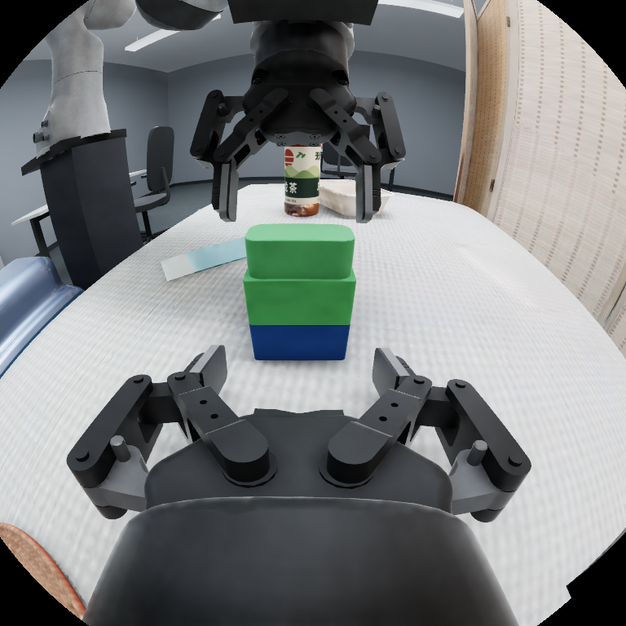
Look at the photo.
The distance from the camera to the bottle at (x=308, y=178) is 41.1 cm.
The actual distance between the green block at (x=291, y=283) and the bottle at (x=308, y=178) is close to 34.1 cm.
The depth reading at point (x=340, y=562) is 1.8 cm.
